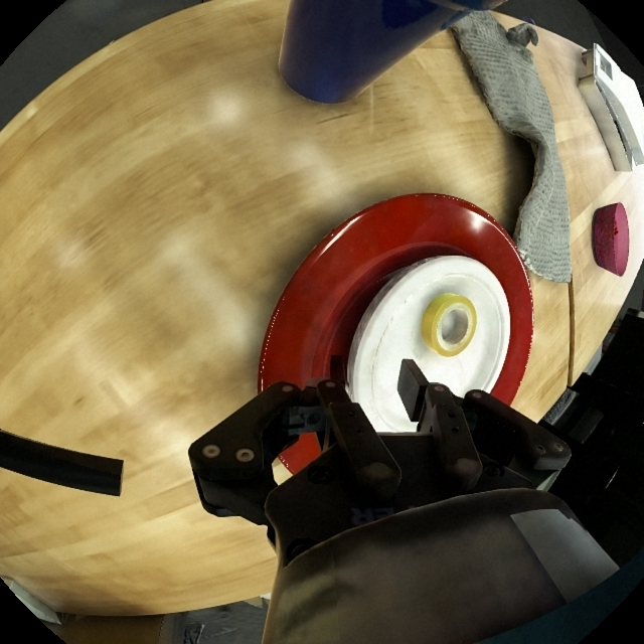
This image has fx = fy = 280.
the pink bowl at (x=613, y=256) distance to camera (cm)	24
the grey knitted animal at (x=528, y=114) distance from viewpoint (cm)	18
the spot at (x=85, y=387) z distance from camera (cm)	15
range the spot at (x=390, y=407) to the grey knitted animal at (x=528, y=114) (cm)	33
depth at the spot at (x=258, y=222) (cm)	16
sensor-to-spot at (x=426, y=88) distance (cm)	17
real distance the spot at (x=119, y=564) to the pink bowl at (x=613, y=256) (cm)	78
distance camera to the spot at (x=470, y=347) (cm)	21
